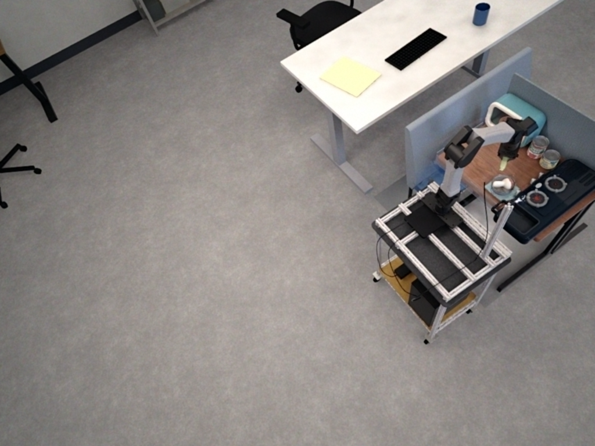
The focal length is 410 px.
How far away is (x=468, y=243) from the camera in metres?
1.735

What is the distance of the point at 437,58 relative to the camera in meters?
2.277

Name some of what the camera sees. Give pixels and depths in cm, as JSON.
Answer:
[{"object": "blue mug", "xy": [480, 14], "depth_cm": 228.6}, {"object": "black keyboard", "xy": [421, 40], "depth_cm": 234.4}, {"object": "toy stove", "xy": [523, 220], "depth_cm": 173.1}]

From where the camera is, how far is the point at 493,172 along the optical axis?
188.9cm

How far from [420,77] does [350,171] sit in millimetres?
806

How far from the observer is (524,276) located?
91.04 inches

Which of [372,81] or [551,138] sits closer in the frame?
[551,138]

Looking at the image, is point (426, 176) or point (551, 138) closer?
point (551, 138)

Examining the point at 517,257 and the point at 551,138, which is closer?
the point at 551,138

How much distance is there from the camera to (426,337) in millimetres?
2168

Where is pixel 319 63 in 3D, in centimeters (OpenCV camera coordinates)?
(13.2, -94.3, 242.4)

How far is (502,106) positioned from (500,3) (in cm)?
96.5

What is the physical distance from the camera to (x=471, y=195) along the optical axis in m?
2.569

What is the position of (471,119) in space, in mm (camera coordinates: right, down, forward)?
(878, -523, 2076)

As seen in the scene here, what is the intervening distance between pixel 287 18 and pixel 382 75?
2.923 feet

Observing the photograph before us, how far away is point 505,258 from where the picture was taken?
5.564 feet

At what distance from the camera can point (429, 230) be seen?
5.841ft

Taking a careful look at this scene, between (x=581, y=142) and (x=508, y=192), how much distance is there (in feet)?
1.195
